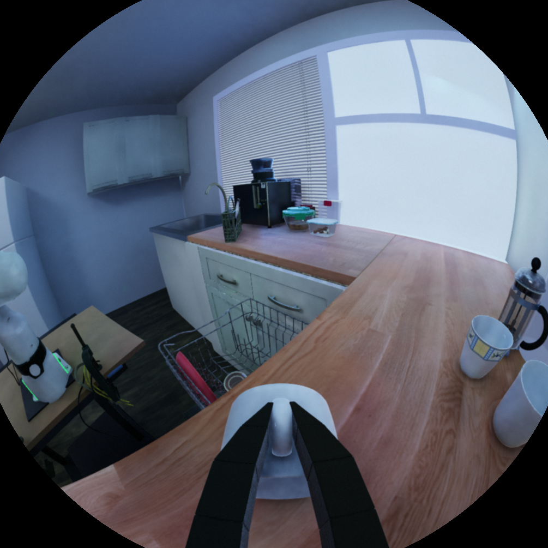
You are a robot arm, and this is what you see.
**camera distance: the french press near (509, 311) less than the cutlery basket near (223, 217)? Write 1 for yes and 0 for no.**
1

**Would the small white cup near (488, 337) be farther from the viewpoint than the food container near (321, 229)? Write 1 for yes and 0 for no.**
0

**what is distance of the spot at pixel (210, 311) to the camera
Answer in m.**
1.24

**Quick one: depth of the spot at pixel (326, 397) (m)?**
0.24

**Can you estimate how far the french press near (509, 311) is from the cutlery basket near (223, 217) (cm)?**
102

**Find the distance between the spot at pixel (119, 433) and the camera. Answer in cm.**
61

